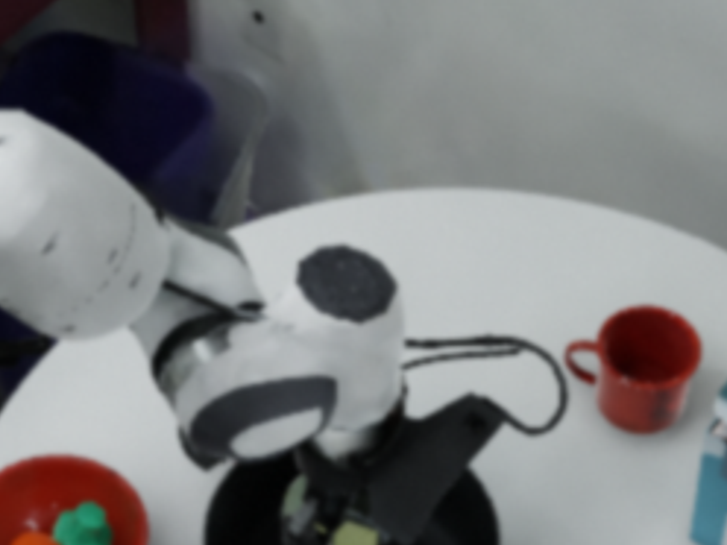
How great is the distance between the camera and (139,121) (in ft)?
9.759

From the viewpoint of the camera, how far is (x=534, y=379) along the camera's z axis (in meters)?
2.157

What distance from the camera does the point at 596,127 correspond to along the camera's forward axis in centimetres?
259.5

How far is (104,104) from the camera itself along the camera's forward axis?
2.973 meters

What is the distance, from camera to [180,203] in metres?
3.052

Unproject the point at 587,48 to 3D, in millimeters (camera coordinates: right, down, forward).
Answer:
(235, -235, 2521)

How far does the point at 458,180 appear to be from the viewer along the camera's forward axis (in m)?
2.825

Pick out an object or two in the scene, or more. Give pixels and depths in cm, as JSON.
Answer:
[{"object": "red cup", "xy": [658, 361], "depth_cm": 215.5}]

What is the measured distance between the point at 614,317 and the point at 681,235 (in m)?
0.200

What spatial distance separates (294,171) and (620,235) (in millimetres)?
855

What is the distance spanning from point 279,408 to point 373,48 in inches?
46.55

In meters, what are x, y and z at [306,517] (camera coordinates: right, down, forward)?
(-0.044, 0.188, 1.820)

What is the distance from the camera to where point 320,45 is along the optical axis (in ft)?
9.293

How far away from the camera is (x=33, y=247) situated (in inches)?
54.59

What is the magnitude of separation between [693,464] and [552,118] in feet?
2.090
